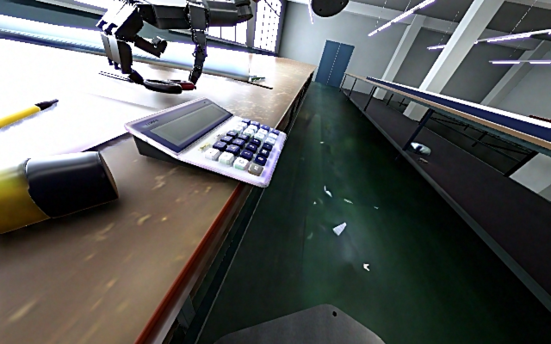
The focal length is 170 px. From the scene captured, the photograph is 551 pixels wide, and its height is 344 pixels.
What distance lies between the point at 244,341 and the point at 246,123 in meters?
0.509

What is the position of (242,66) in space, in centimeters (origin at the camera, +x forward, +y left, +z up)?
(67.6, 13.5, 42.8)

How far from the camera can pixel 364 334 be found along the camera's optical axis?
459mm

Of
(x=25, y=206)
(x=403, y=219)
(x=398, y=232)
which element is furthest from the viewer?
(x=403, y=219)

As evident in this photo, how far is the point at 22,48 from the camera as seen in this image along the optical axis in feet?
1.580

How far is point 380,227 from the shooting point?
4.498ft

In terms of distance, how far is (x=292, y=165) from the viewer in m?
1.891

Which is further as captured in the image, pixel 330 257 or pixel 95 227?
pixel 330 257

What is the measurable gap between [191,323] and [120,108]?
703 millimetres

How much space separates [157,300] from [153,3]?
0.436 metres

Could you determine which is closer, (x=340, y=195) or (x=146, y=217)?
(x=146, y=217)

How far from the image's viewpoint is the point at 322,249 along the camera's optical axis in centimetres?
110.6

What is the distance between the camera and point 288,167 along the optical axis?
1.848 meters

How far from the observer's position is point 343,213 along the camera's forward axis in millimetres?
1421

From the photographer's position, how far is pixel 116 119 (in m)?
0.244

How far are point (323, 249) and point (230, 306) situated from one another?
0.633 meters

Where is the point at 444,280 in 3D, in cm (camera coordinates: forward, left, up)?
(109.3, -111.1, -71.5)
